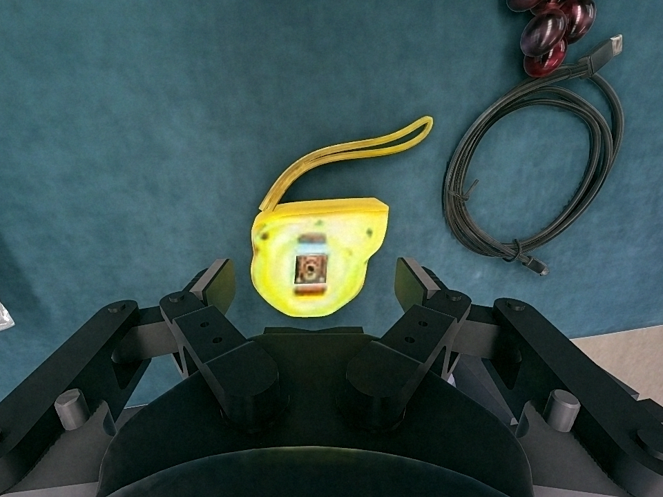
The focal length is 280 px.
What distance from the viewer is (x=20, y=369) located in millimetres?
179

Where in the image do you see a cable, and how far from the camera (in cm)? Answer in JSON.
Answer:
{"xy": [581, 67], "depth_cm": 16.5}

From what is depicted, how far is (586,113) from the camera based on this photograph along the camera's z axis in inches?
7.48

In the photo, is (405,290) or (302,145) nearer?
(405,290)

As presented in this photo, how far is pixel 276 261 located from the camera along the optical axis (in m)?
0.15

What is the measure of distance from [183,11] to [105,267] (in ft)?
0.50

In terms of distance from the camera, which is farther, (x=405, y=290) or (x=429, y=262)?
(x=429, y=262)

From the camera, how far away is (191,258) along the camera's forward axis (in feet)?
0.58

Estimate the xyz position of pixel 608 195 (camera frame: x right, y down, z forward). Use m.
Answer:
(0.198, -0.039, 0.220)

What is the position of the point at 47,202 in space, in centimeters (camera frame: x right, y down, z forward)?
(-16.5, -2.7, 14.9)

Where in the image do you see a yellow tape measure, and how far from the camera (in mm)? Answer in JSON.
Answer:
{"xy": [335, 238], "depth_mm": 154}

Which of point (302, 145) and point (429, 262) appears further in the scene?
point (429, 262)

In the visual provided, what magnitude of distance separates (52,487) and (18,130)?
0.18 m

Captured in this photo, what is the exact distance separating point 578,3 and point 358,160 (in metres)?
0.13

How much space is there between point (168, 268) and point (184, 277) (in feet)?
0.04

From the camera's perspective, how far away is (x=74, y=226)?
0.16 metres

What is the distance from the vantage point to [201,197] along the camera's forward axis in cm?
16.5

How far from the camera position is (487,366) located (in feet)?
0.34

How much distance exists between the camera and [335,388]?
66mm
